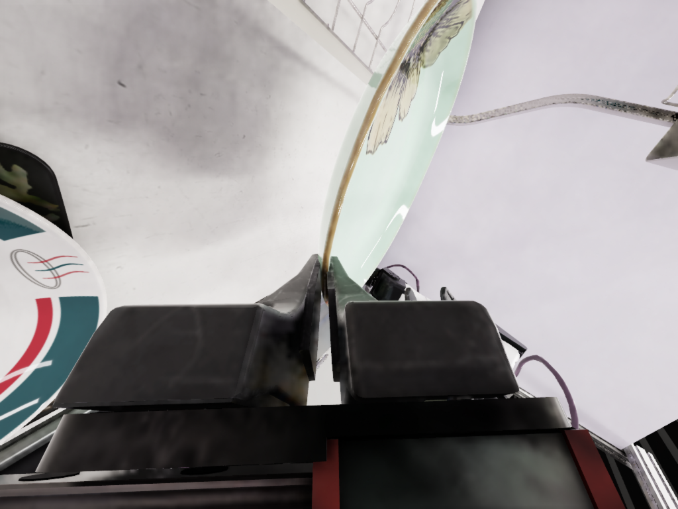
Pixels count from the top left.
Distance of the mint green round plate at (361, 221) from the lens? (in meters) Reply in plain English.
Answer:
The camera is separated from the mint green round plate at (361, 221) by 0.189 m.
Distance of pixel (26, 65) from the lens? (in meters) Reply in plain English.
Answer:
The camera is separated from pixel (26, 65) by 0.119 m.
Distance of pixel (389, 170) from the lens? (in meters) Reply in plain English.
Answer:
The camera is separated from pixel (389, 170) by 0.192 m.
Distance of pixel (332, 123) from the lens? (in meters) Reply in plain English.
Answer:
The camera is separated from pixel (332, 123) by 0.338 m.
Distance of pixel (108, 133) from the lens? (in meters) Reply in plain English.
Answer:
The camera is separated from pixel (108, 133) by 0.155 m.
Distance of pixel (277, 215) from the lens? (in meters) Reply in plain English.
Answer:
The camera is separated from pixel (277, 215) by 0.334 m.
